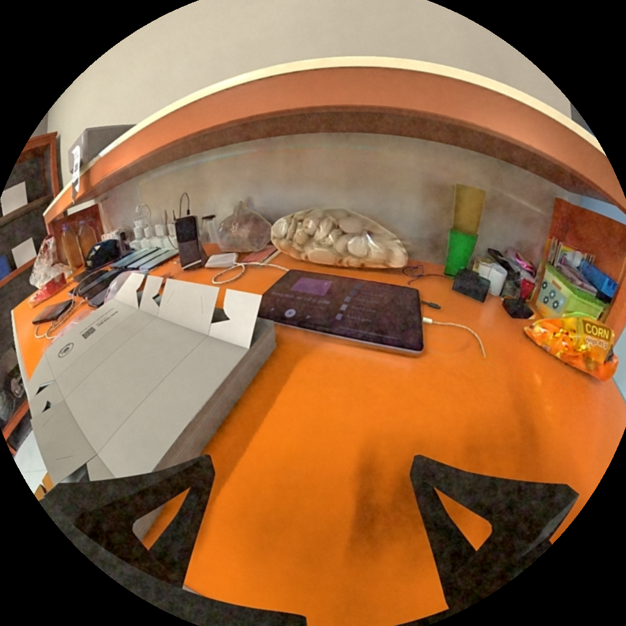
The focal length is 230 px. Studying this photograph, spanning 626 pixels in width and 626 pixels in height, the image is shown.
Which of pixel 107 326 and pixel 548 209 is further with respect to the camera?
pixel 548 209

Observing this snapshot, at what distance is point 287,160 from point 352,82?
1.289 ft

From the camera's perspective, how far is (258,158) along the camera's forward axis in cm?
50.6

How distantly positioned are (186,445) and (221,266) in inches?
16.99

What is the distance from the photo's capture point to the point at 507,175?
0.342 meters

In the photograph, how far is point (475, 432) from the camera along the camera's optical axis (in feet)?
0.540

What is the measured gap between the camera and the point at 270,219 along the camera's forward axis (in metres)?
0.599

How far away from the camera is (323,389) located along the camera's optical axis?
0.225m

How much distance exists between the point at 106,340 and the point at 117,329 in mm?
25

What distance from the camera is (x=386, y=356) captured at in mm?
263

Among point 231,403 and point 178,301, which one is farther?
point 178,301

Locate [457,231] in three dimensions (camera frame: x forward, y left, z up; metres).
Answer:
(0.393, -0.302, 0.169)

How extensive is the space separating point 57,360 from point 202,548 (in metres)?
0.309

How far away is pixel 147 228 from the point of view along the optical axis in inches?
27.20

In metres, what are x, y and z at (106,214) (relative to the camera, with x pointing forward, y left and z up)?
(0.769, 1.070, 0.509)

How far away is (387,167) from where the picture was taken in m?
0.443

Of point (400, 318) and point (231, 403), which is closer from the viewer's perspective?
point (231, 403)
